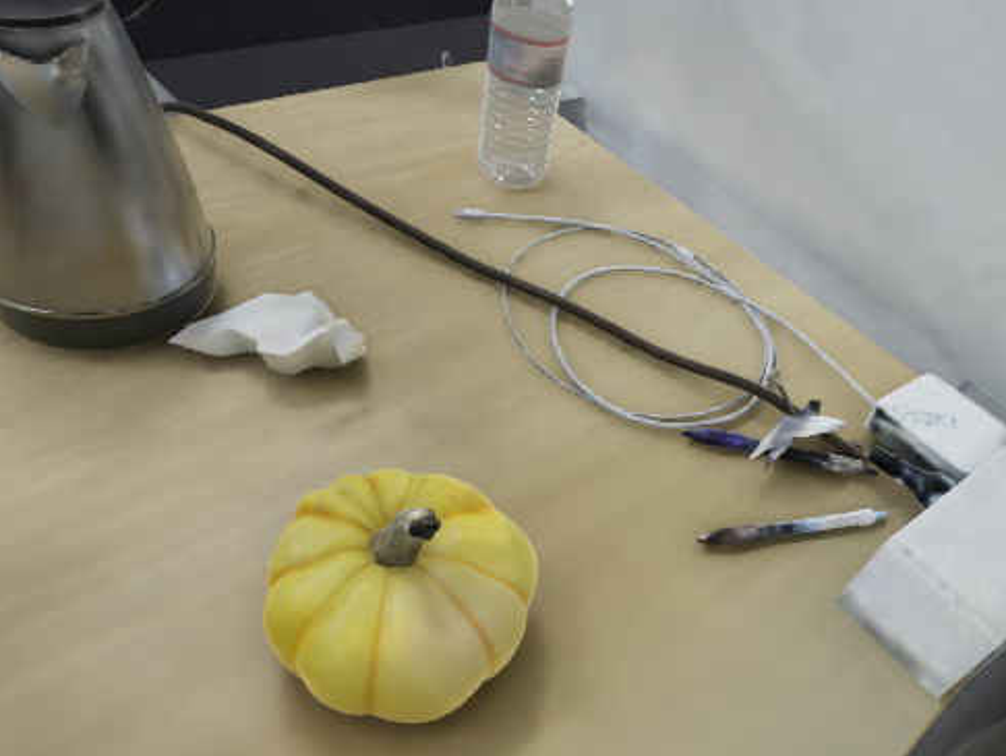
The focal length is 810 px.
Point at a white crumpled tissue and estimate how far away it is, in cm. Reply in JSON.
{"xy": [299, 342], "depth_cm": 50.2}
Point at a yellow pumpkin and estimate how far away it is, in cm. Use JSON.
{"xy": [444, 603], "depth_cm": 36.5}
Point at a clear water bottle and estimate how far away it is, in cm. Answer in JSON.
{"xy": [520, 96], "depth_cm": 65.5}
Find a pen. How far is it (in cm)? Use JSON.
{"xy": [808, 458], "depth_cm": 55.9}
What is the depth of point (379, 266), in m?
0.615
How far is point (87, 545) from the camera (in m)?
0.418
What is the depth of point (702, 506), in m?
0.522
